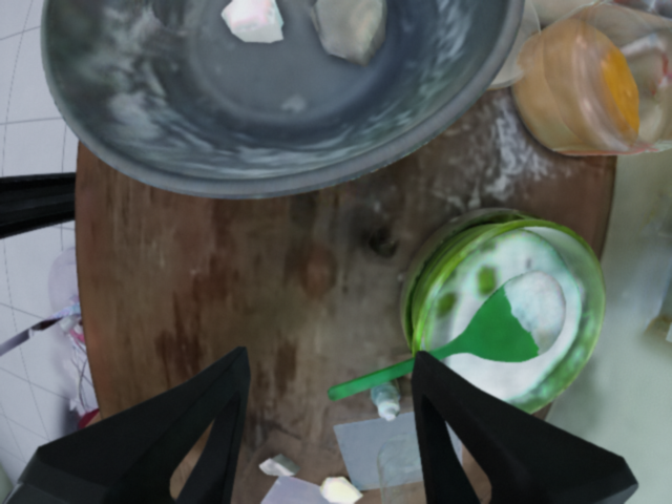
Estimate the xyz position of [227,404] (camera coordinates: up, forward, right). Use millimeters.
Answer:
(-46, 96, -33)

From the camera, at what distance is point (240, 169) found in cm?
14.1

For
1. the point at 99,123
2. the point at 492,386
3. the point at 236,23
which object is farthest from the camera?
the point at 492,386

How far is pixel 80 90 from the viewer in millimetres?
108

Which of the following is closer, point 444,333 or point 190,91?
point 190,91

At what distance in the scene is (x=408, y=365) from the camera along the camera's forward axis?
20.7 centimetres

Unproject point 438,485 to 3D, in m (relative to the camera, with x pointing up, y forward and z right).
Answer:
(-0.065, 0.079, 0.028)

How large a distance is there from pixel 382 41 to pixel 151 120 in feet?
0.440

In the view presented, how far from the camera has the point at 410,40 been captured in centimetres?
17.1

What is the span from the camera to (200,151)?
151mm

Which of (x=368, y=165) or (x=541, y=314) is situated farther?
(x=541, y=314)

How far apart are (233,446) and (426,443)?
0.056 m

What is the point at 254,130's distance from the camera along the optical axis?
186mm

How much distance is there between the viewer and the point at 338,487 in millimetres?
309

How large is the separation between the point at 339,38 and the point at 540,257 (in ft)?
0.692

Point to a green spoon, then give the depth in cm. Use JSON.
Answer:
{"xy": [499, 327], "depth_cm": 23.2}

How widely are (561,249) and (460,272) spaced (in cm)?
8.6

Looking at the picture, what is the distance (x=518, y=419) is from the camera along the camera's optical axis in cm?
5.8
